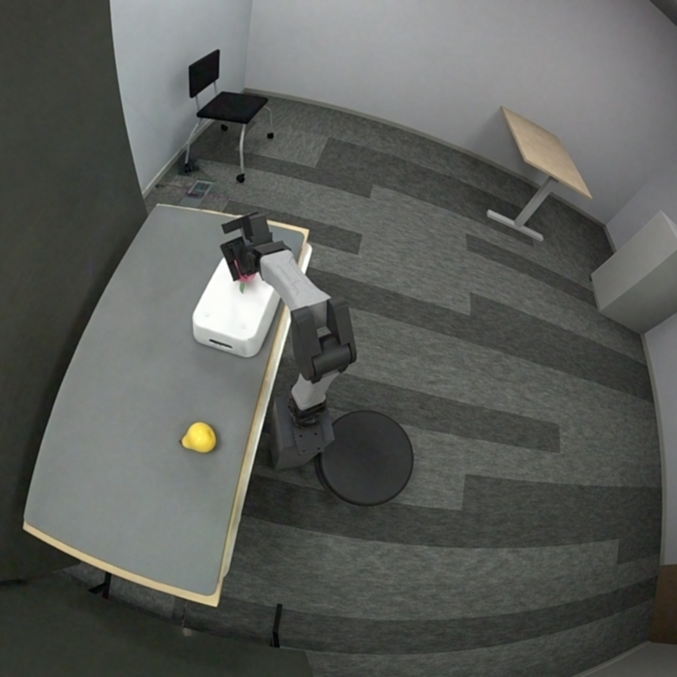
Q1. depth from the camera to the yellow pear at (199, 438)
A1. ~29.7 in

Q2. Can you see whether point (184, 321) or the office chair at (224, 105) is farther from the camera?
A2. the office chair at (224, 105)

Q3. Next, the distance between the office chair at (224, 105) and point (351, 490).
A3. ~103.7 in

